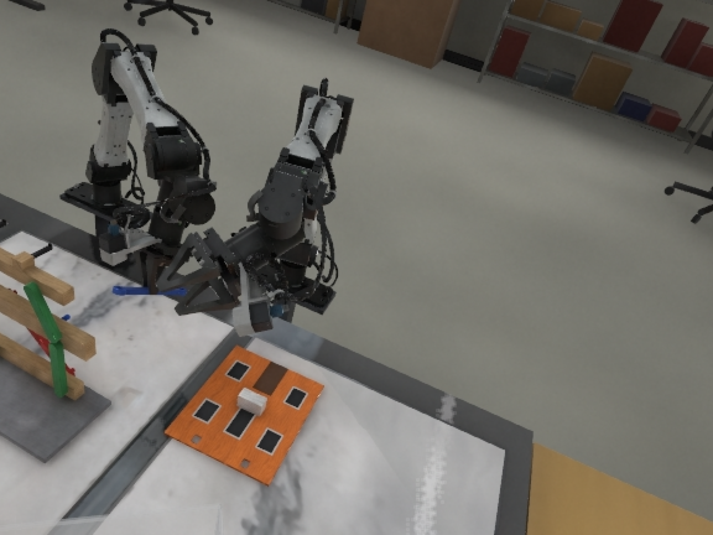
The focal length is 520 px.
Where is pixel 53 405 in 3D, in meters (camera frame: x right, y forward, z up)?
(-0.480, 0.817, -0.218)

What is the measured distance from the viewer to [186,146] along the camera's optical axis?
869mm

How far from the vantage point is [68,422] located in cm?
80.1

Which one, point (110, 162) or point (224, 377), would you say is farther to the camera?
point (110, 162)

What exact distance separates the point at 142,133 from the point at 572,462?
101.4 cm

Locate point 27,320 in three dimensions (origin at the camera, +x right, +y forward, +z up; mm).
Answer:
(-493, 771, -79)

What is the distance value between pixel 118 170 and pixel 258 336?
1.667 ft

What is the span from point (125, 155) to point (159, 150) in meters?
0.37

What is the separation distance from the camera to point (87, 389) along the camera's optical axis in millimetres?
855

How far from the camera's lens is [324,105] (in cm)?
87.5

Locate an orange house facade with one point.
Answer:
(248,406)

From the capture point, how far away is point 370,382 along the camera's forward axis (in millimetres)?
1037

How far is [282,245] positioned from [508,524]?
58.8cm

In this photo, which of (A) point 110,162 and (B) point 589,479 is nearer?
(B) point 589,479

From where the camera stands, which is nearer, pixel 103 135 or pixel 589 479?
pixel 589 479

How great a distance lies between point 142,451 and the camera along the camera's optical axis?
80.6 cm

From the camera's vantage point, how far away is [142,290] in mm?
907

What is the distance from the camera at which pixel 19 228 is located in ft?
3.74
